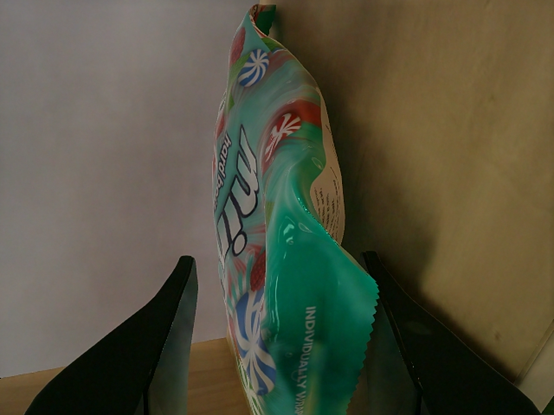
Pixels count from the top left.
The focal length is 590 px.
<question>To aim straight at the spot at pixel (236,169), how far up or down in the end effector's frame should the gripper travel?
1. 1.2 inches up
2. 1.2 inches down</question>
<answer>1. 1.2 inches up</answer>
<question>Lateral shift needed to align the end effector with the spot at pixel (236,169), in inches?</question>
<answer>0.6 inches left.</answer>
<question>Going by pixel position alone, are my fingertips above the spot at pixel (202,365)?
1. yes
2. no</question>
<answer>1. yes</answer>
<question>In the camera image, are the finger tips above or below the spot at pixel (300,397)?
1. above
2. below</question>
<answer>1. above</answer>
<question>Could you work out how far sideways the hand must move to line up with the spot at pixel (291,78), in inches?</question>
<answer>0.2 inches right.</answer>
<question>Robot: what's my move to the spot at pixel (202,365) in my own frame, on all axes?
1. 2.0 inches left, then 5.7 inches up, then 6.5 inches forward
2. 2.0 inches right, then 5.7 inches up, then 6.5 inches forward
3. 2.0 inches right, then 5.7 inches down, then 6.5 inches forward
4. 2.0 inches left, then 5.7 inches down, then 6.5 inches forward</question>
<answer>4. 2.0 inches left, then 5.7 inches down, then 6.5 inches forward</answer>
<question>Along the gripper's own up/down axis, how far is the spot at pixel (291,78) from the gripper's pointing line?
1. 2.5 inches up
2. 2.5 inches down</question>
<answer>1. 2.5 inches up</answer>
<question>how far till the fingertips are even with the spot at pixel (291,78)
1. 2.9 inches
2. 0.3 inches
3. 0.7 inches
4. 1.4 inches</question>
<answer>4. 1.4 inches</answer>
